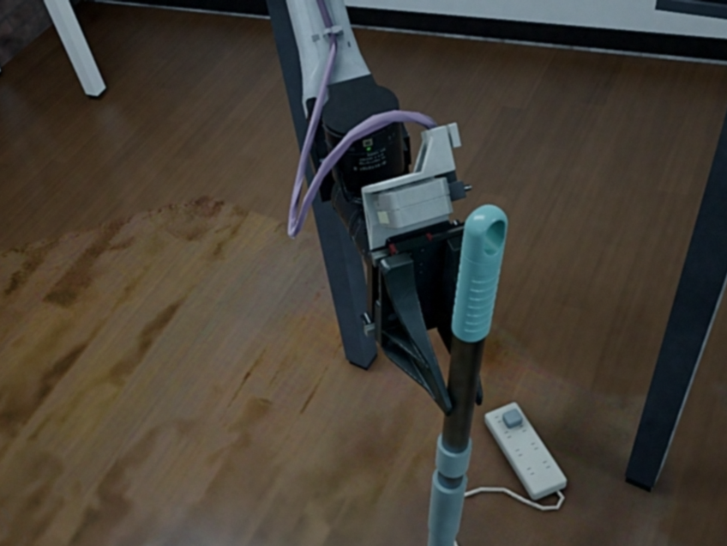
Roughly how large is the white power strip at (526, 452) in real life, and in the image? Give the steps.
True span: about 19.8 cm
Opposite edges: (499, 408), (551, 492)
Span in the image = sqrt((551 - 499)^2 + (492 - 408)^2) = 99 px
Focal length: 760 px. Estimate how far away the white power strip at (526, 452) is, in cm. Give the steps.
Depth = focal length * true span / span in the image = 760 * 19.8 / 99 = 152.0 cm
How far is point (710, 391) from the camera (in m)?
1.53
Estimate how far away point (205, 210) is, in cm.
217.5
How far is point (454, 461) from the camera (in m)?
0.61
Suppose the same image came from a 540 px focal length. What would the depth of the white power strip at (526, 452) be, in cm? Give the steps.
Depth = focal length * true span / span in the image = 540 * 19.8 / 99 = 108.0 cm
